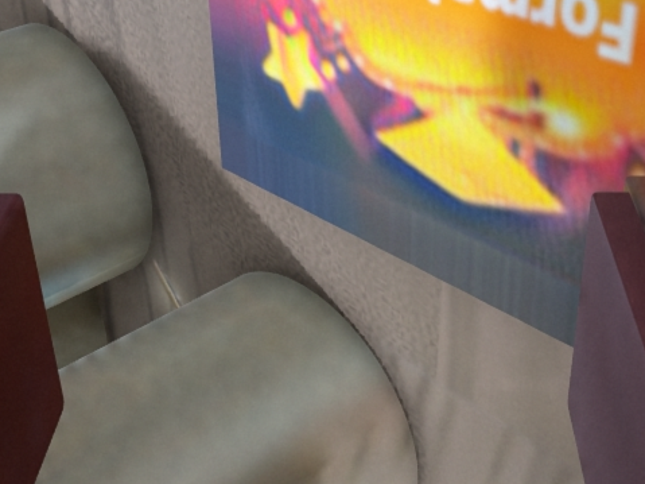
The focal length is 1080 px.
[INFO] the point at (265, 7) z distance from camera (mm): 179
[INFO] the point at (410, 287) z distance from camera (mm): 184
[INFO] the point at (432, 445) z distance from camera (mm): 197
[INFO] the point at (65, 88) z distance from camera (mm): 227
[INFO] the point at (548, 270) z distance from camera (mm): 154
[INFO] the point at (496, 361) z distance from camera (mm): 174
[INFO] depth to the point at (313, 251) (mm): 201
